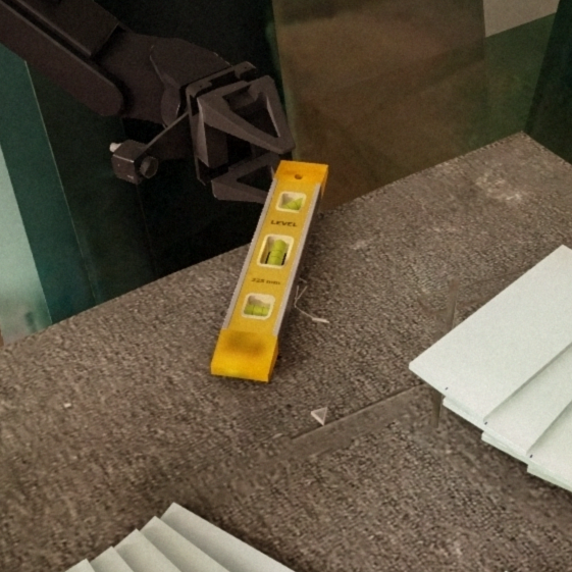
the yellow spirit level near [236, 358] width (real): 4.1 cm.
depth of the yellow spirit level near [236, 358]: 65.7 cm.
